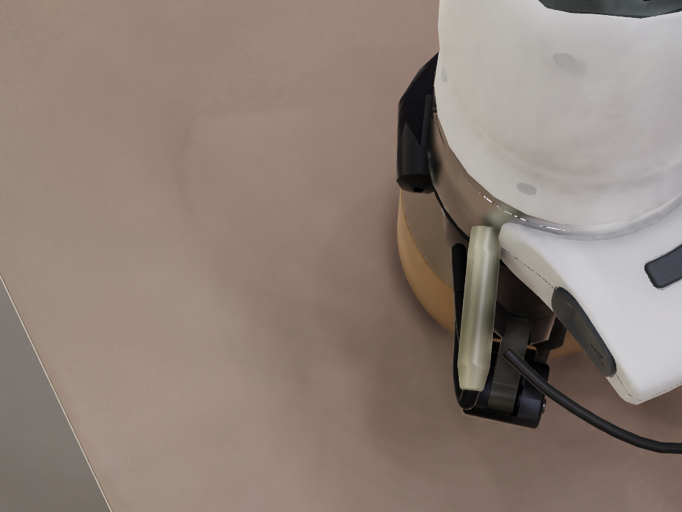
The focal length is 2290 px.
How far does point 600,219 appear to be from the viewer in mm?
673

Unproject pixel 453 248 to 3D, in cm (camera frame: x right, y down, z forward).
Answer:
(3.6, -0.2, 73.8)

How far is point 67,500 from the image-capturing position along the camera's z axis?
71.25 inches

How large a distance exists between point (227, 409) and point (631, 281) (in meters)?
0.27

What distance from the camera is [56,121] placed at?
3.131 ft

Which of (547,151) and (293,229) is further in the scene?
(293,229)

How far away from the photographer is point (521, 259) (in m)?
0.70

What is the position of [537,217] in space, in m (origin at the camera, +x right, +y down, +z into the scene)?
(0.058, -0.011, 0.677)

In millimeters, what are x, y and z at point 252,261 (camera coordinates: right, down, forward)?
(-36, 2, 934)

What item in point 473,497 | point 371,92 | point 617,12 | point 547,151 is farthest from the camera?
point 371,92

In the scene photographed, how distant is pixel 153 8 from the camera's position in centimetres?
97.3

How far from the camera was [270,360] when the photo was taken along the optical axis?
92.0 cm

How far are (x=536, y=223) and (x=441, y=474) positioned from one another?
0.24m

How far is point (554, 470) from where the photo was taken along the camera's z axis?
906mm

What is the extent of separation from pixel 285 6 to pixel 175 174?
89 mm

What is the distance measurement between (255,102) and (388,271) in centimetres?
9.3

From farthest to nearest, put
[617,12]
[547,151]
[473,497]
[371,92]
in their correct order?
[371,92]
[473,497]
[547,151]
[617,12]

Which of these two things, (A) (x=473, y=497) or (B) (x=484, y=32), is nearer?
(B) (x=484, y=32)

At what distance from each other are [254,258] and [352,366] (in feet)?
0.20

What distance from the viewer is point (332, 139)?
95.3 centimetres

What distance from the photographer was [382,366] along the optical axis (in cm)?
92.0

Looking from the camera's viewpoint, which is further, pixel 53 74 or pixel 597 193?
pixel 53 74

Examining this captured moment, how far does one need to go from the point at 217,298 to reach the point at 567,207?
28.7cm
